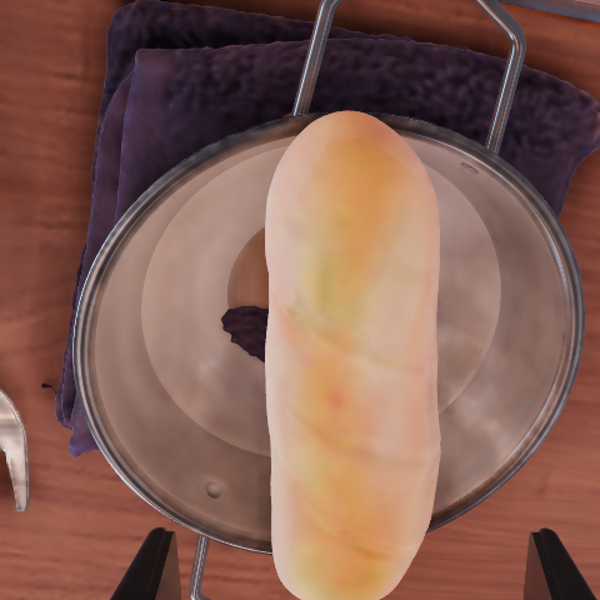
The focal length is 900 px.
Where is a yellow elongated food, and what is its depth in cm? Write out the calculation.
Location: (385, 431)
Edges: (265, 356), (437, 355)
Apparent span = √((437 - 265)² + (356 - 355)²) = 172 px
Real span ≈ 3.0 cm
Depth = focal length × real span / apparent span = 900 × 3.0 / 172 = 15.7 cm
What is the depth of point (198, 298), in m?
0.193
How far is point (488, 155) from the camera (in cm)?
15.7
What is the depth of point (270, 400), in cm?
16.3
